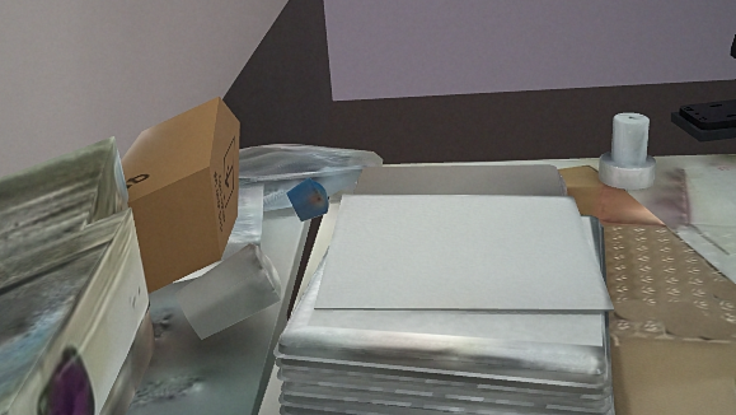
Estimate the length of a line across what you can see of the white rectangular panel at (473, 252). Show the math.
Real span: about 19.4 cm
Edges: (328, 252), (593, 252)
Span in pixels = 593 - 328 = 265 px
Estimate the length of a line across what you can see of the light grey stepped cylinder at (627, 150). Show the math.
Real span: about 8.6 cm
Edges: (627, 113), (627, 189)
Span in pixels = 189 - 113 = 76 px
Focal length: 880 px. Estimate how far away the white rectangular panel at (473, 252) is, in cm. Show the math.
Distance = focal length * real span / span in pixels = 880 * 19.4 / 265 = 64.4 cm
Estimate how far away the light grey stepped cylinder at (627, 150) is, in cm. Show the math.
Distance = focal length * real span / span in pixels = 880 * 8.6 / 76 = 99.6 cm
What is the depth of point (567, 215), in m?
0.688
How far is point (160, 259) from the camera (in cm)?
73.4
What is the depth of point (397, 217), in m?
0.712
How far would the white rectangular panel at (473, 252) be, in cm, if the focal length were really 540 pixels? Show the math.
Distance = focal length * real span / span in pixels = 540 * 19.4 / 265 = 39.5 cm
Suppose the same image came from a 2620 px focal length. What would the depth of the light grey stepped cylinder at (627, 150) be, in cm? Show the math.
Distance = focal length * real span / span in pixels = 2620 * 8.6 / 76 = 296.5 cm
